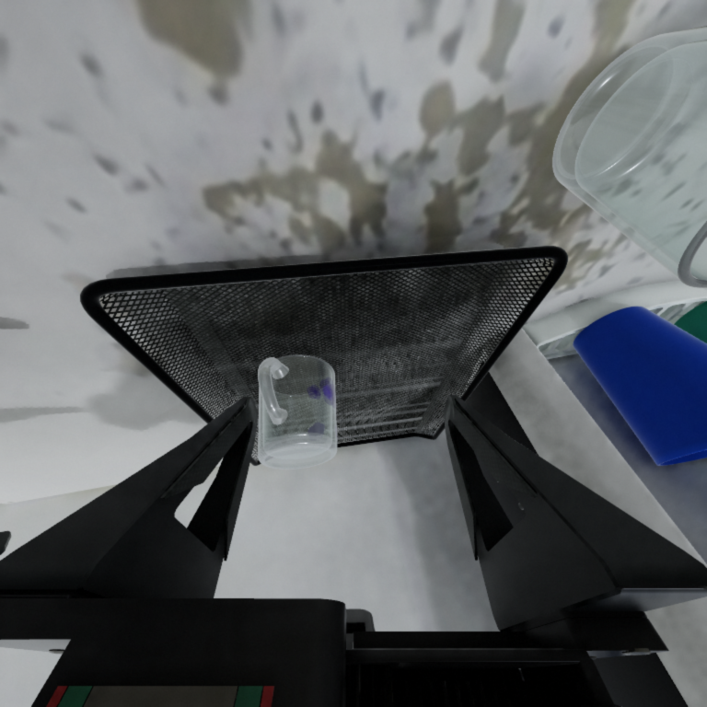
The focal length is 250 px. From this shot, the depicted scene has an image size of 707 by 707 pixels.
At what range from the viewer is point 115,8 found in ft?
0.269

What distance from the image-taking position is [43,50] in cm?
8.6

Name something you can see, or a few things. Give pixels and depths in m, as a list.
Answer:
- black mesh tray (214, 348): 0.202 m
- blue plastic cup (618, 342): 0.194 m
- clear glass mug (290, 414): 0.188 m

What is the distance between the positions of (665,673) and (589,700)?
185 mm

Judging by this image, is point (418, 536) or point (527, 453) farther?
point (418, 536)

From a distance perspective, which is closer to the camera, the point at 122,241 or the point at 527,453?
the point at 527,453

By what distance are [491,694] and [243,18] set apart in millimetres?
218

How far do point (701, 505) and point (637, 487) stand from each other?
70 millimetres

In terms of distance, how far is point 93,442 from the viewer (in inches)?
11.94

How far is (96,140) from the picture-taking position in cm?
10.5

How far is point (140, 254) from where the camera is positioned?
143 millimetres

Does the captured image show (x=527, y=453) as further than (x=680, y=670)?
No

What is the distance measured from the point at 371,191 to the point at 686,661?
0.291 meters

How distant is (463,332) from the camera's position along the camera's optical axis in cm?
24.2

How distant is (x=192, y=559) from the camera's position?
0.265ft

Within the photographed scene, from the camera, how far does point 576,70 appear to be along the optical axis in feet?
0.360

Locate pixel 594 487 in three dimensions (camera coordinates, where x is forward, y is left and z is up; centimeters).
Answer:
(16.7, -16.1, -9.0)

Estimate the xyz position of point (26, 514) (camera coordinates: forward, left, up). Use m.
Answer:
(0.423, 0.557, -0.273)
